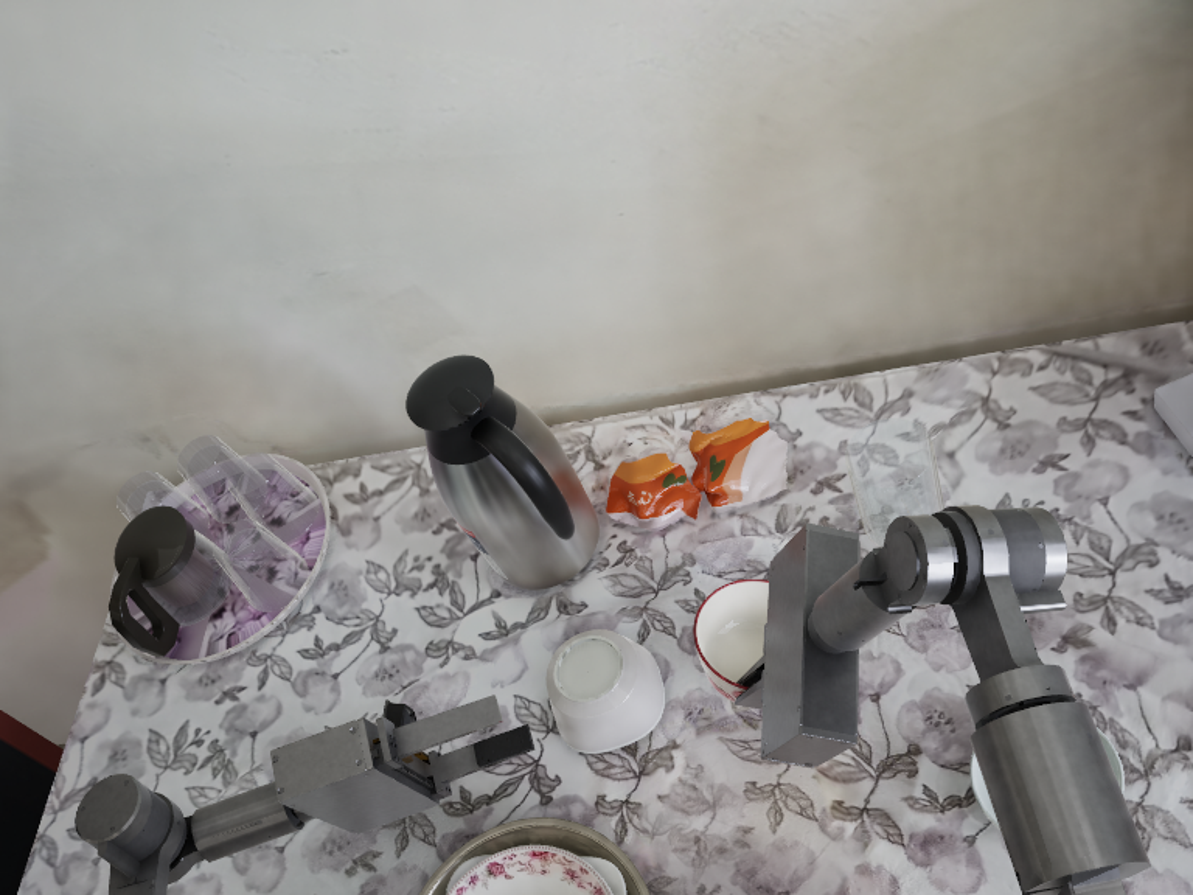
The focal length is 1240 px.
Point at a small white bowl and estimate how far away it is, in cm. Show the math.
Position in the image: (587, 678)
Endpoints: (588, 631), (622, 746)
Size in the image = √((622 − 588)² + (746 − 631)²) = 120 px
True size ≈ 11.2 cm
Distance from the camera = focal length × true size ÷ size in the image = 1240 × 11.2 ÷ 120 = 115.7 cm
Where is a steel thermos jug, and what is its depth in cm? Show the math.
Position in the image: (533, 538)
Endpoints: (466, 535), (571, 466)
Size in the image = √((571 − 466)² + (535 − 466)²) = 126 px
True size ≈ 12.6 cm
Distance from the camera = focal length × true size ÷ size in the image = 1240 × 12.6 ÷ 126 = 124.0 cm
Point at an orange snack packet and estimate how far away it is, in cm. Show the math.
Position in the image: (729, 473)
Endpoints: (691, 476), (785, 453)
Size in the image = √((785 − 691)² + (476 − 453)²) = 97 px
True size ≈ 10.2 cm
Distance from the camera = focal length × true size ÷ size in the image = 1240 × 10.2 ÷ 97 = 130.4 cm
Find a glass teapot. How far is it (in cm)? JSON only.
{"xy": [185, 591], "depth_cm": 138.3}
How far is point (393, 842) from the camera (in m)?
1.182
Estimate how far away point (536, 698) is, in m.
1.227
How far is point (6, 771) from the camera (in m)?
1.482
